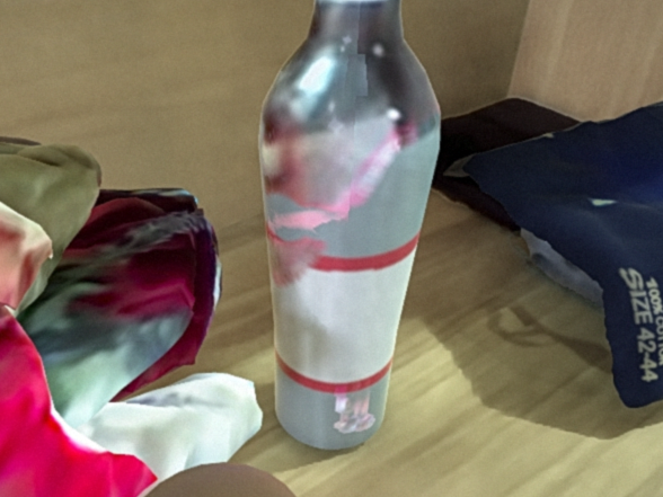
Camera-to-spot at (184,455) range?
7.0 in

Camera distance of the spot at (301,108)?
9.7 in

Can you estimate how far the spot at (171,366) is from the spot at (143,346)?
1.1 in

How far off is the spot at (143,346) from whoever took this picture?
7.3 in

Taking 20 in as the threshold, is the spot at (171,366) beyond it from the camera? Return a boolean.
false

